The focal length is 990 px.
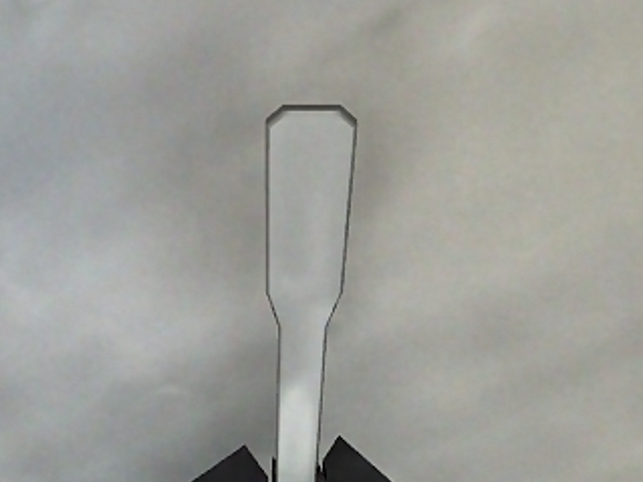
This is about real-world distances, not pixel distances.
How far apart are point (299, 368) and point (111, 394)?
2.18 inches

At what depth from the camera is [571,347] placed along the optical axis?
148 mm

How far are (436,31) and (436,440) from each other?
74mm

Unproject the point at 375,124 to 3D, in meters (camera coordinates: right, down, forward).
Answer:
(0.006, -0.014, 0.120)

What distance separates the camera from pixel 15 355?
5.63 inches

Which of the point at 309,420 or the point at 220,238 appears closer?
the point at 309,420

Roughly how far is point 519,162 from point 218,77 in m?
0.039

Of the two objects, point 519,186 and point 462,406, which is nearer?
point 519,186

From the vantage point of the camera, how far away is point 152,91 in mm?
115

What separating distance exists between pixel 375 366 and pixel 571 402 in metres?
0.032

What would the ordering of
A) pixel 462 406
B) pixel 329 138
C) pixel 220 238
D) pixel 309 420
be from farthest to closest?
pixel 462 406 → pixel 220 238 → pixel 309 420 → pixel 329 138

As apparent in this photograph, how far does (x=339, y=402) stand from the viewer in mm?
154

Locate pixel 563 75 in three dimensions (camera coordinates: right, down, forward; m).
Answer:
(0.028, -0.019, 0.117)

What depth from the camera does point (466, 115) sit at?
0.120 m

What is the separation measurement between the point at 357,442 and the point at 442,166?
0.184ft

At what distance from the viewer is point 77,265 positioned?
0.132 metres

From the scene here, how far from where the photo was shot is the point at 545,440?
0.163 metres

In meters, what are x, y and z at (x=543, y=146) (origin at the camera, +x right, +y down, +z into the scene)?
(0.027, -0.011, 0.124)

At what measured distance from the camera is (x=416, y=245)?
0.436 feet

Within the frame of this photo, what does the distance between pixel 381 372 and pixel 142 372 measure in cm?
3.6

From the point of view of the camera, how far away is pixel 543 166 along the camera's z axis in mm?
126

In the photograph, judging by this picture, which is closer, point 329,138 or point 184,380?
point 329,138

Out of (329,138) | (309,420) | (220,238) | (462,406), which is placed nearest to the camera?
(329,138)
